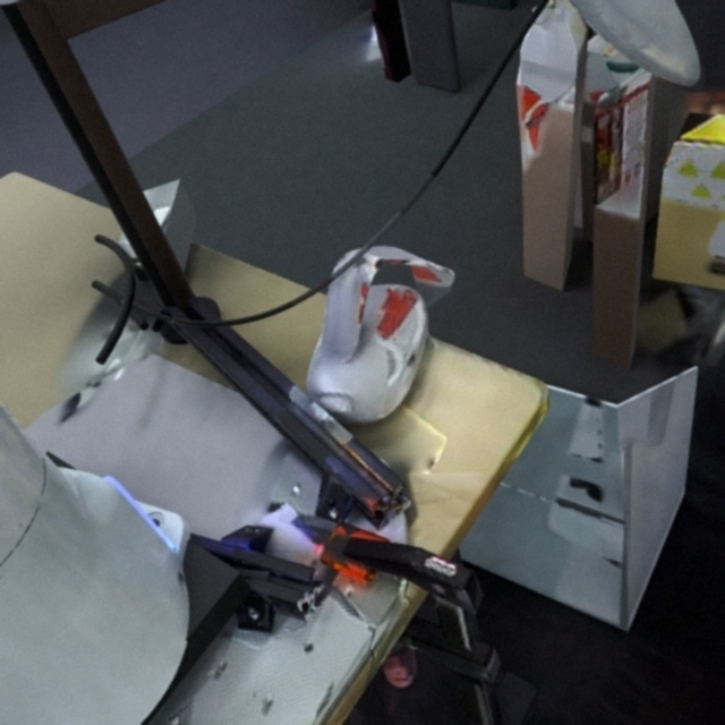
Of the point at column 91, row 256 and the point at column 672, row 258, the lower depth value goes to the point at column 91, row 256.
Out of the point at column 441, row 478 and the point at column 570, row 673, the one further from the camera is the point at column 570, row 673.
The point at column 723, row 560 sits 1226 mm from the camera.
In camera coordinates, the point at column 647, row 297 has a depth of 1671 mm.
